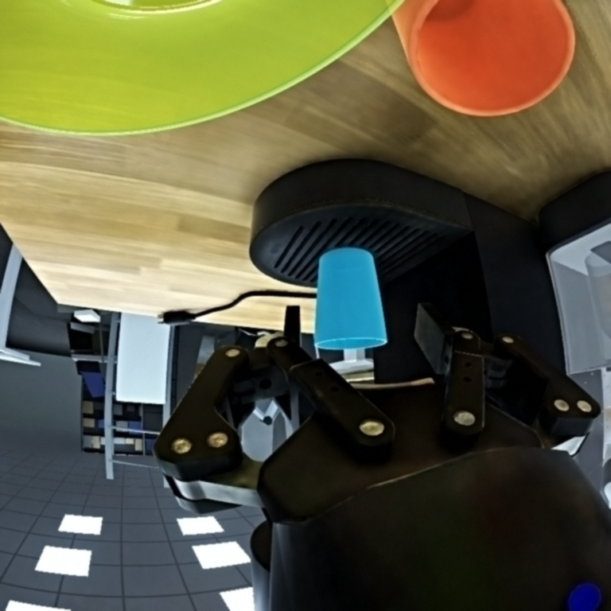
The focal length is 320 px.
Please report the distance between the lens and the black power cord near (174, 316).
Options: 414 mm | 195 mm | 880 mm | 1873 mm
414 mm
Of point (297, 293) and point (239, 175), which sits deeper in the scene?
Options: point (297, 293) | point (239, 175)
point (297, 293)
distance camera the blue cup near (340, 311)
Options: 165 mm | 76 mm
165 mm
Depth to point (332, 374), please.
Options: 174 mm | 96 mm
96 mm
Based on this photo, what's the distance between point (332, 374) and the black power cord near (174, 316)?
Options: 370 mm | 184 mm | 1494 mm | 744 mm
370 mm
